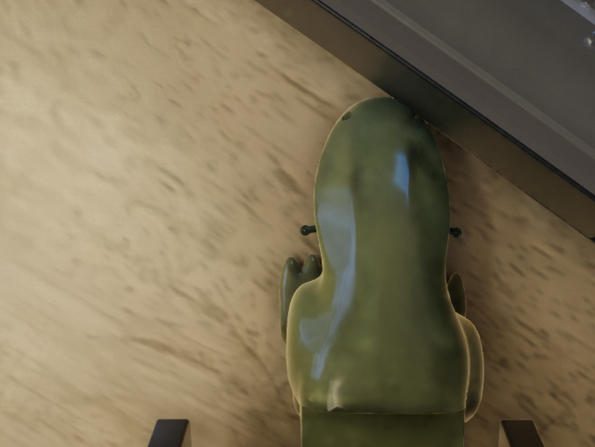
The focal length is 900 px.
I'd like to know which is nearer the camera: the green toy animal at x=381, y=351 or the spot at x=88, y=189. green toy animal at x=381, y=351
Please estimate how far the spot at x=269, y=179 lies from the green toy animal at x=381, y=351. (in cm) 7.1
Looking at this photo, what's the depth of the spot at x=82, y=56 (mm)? 232
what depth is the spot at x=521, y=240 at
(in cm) 22.7
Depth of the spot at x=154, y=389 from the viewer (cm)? 23.1
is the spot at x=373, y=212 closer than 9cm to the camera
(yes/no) No.
